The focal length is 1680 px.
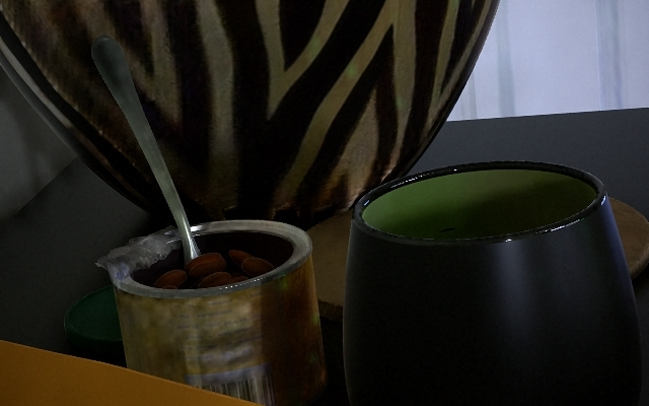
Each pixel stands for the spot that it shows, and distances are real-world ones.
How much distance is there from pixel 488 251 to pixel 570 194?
77mm

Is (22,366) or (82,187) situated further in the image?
(82,187)

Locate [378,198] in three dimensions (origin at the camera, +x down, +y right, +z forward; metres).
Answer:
(-0.002, 0.019, 0.600)

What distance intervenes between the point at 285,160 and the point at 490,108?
88.7 cm

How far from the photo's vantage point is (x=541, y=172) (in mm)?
608

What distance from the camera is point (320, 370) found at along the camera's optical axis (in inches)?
27.71

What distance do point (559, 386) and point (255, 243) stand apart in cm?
22.3

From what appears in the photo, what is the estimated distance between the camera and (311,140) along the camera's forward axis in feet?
2.789

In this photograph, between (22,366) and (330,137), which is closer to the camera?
(22,366)

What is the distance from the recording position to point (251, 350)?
671 millimetres

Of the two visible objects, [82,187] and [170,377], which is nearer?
[170,377]

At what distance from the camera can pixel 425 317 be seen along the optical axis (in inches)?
21.45

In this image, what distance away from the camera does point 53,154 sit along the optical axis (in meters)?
1.065

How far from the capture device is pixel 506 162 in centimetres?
61.4

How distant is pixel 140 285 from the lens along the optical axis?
0.678m

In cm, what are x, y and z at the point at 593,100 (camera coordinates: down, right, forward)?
(-10.8, 28.6, 178.8)

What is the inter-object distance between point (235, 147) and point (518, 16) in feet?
2.997
